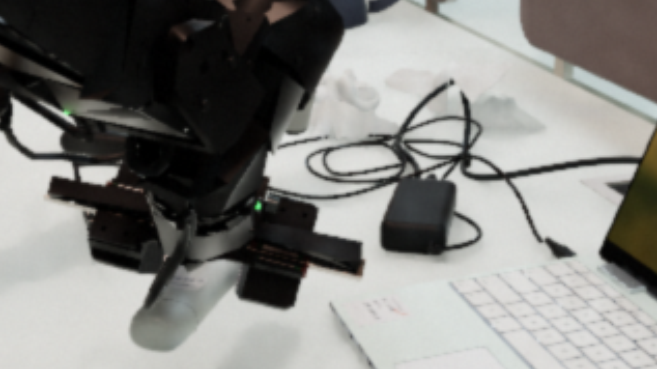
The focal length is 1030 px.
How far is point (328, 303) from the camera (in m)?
0.727
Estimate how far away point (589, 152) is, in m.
1.036
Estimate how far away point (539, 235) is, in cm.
83.9
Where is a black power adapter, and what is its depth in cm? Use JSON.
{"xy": [409, 212], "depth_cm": 82.0}
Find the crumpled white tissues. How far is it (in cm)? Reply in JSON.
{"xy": [506, 112], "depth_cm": 111.1}
